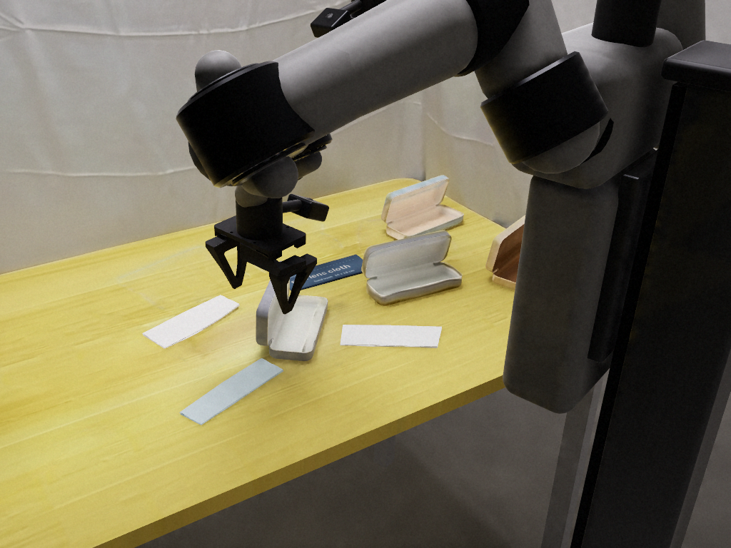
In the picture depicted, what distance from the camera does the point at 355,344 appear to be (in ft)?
3.827

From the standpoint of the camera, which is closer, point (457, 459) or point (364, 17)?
point (364, 17)

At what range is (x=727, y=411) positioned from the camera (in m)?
2.245

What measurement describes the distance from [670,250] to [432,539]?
3.958 feet

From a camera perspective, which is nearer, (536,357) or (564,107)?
(564,107)

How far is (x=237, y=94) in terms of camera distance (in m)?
0.552

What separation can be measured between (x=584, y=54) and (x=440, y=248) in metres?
0.652

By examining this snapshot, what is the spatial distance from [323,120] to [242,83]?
6.8 cm

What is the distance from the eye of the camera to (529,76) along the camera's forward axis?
2.158 ft

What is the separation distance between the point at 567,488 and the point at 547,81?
980 mm

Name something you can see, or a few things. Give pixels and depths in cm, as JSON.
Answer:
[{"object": "blue glasses case", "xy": [420, 218], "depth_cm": 154.6}, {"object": "grey glasses case", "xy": [401, 265], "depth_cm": 133.3}, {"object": "white cloth", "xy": [162, 337], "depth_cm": 116.8}]

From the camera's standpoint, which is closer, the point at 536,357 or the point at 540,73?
the point at 540,73

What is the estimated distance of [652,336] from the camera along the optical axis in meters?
0.834

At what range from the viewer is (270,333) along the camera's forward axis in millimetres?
1154

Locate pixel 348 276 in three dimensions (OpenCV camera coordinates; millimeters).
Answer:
(-28, 4, 1345)

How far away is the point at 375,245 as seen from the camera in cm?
127.1

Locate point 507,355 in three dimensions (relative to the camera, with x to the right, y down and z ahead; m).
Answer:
(0.166, 0.095, 0.926)

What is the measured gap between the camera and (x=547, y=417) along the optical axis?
2.200 m
